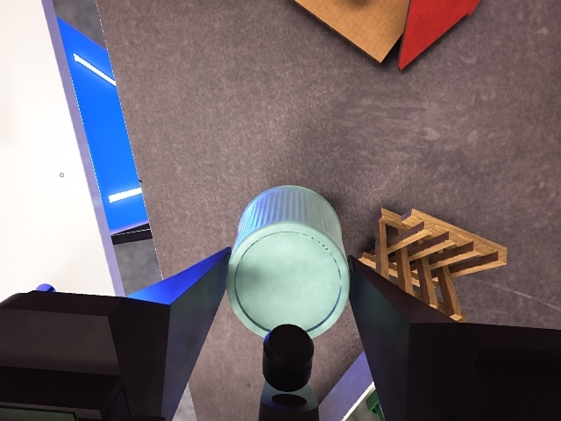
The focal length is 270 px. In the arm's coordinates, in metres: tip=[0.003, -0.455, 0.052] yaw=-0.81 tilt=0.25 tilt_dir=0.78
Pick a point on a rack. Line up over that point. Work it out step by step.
Rack: at (412, 224)
Going straight down, the gripper lands at: (289, 219)
Error right in the picture ≈ 0.095 m
Error up in the picture ≈ 0.013 m
Picture right, in the arm's axes = (cos(yaw), sin(yaw)) = (cos(-0.81), sin(-0.81)) = (0.689, -0.724)
Picture up, in the arm's axes = (-sin(yaw), cos(yaw)) = (0.724, 0.689)
Move = error right * picture right + error up * picture up = 0.095 * (0.689, -0.724) + 0.013 * (0.724, 0.689) = (0.075, -0.060) m
New position = tip + move = (0.003, -0.455) + (0.075, -0.060) = (0.078, -0.515) m
Distance to move = sqrt(0.075^2 + (-0.060)^2) = 0.096 m
Lined up to begin with (within 0.02 m)? 0.096 >= 0.02, so no
